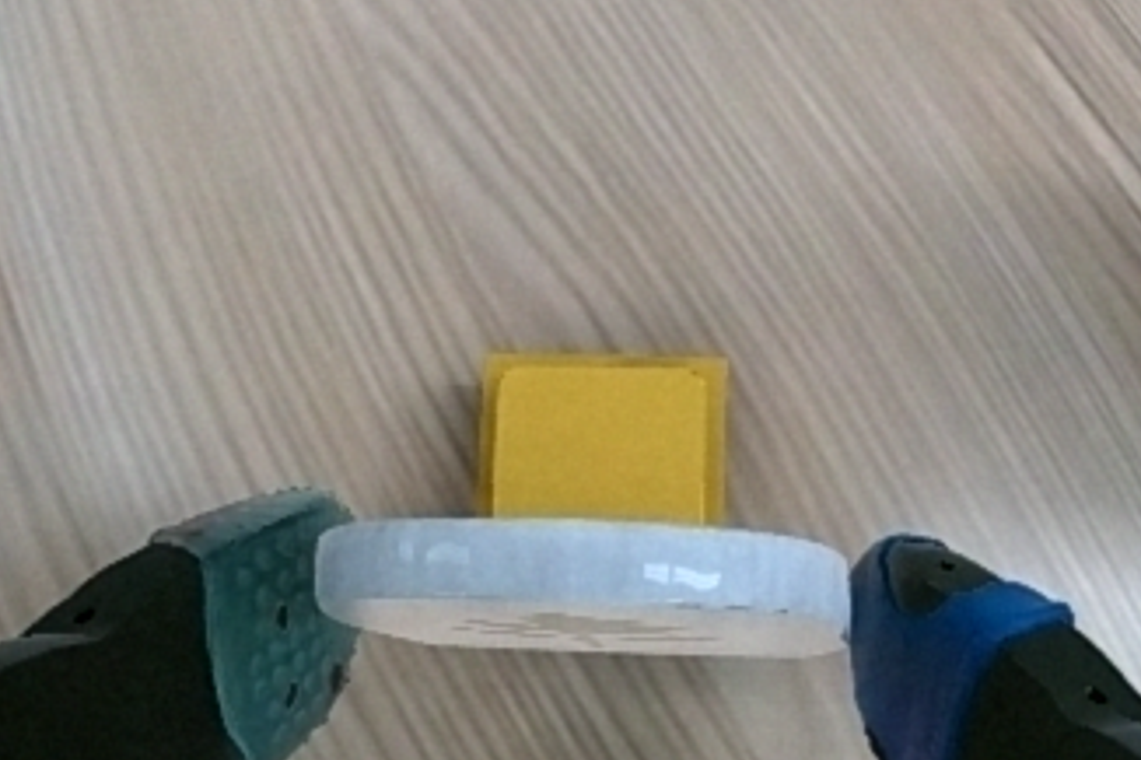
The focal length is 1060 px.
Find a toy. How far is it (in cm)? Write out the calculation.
Position in the image: (565, 429)
Endpoints: (581, 651), (590, 354)
Size in the image = √((590 - 581)² + (651 - 354)²) = 297 px
Physical size ≈ 3.8 cm
Depth = focal length × physical size / size in the image = 1060 × 3.8 / 297 = 13.6 cm
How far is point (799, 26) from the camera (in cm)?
16.7
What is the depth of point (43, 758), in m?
0.07
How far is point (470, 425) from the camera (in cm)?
15.8
